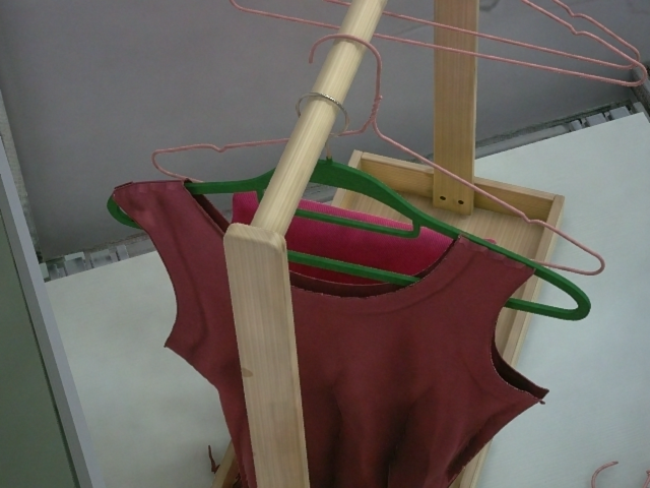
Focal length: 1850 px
Question: From where the camera sits, does the wooden clothes rack at <252, 252> lie nearer than the pink hanger at <522, 215>? Yes or no?
Answer: yes

Question: Range to the green hanger at <346, 176>?
Answer: 1.44 m

Question: Say how much deeper the spot at <649, 407> sits than the spot at <285, 355>.
Answer: 0.50 m

Question: farther from camera: the spot at <473, 73> or the spot at <209, 215>?
Answer: the spot at <473, 73>

Question: Say the depth of the spot at <371, 218>.
Answer: 1.59 m

Question: Checking: how far is the spot at <537, 389> from my camera right now?
Answer: 1.61 m

Question: i need the depth for the spot at <433, 476>
Answer: 1.68 m

Question: Calculate the distance from the wooden clothes rack at <252, 252> to the green hanger at <346, 176>.
Answer: 0.17 m

